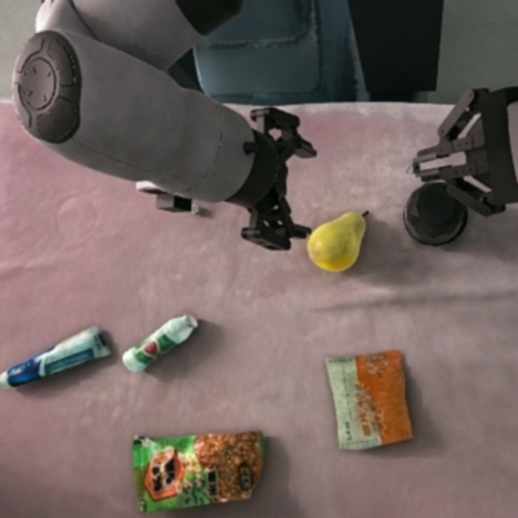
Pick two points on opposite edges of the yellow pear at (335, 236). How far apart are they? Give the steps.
Physical size ~ 7.6 cm
Opposite edges: (327, 269), (341, 216)
Size in the image = sqrt((341 - 327)**2 + (269 - 216)**2) = 55 px
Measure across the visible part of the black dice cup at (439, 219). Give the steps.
Physical size ~ 7.4 cm
Opposite edges: (413, 192), (454, 234)
Size in the image = sqrt((454 - 413)**2 + (234 - 192)**2) = 59 px
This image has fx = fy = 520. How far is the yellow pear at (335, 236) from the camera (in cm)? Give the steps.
Distance = focal length * physical size / size in the image = 520 * 7.6 / 55 = 71.9 cm
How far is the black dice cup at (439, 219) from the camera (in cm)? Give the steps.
Distance = focal length * physical size / size in the image = 520 * 7.4 / 59 = 65.2 cm
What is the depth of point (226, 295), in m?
0.768
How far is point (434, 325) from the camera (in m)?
0.695
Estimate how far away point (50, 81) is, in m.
0.333
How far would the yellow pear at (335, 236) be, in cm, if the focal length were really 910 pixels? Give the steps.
Distance = focal length * physical size / size in the image = 910 * 7.6 / 55 = 125.7 cm
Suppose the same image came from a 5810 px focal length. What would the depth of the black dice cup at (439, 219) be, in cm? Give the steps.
Distance = focal length * physical size / size in the image = 5810 * 7.4 / 59 = 728.7 cm
